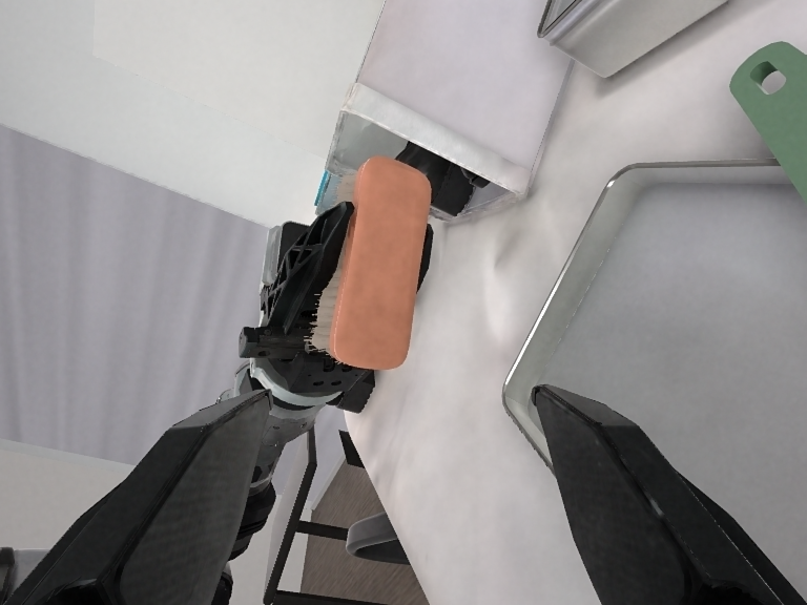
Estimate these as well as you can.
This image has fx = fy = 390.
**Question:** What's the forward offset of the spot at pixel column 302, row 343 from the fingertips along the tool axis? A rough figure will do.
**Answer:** about 0.10 m

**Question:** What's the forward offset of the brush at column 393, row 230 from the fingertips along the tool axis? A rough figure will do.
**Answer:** about 0.08 m

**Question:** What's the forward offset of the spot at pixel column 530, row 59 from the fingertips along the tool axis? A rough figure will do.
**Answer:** about 0.32 m

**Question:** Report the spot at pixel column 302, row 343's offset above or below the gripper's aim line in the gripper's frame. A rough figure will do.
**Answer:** 0.04 m down

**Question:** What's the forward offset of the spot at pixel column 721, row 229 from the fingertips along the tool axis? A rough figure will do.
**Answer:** about 0.09 m

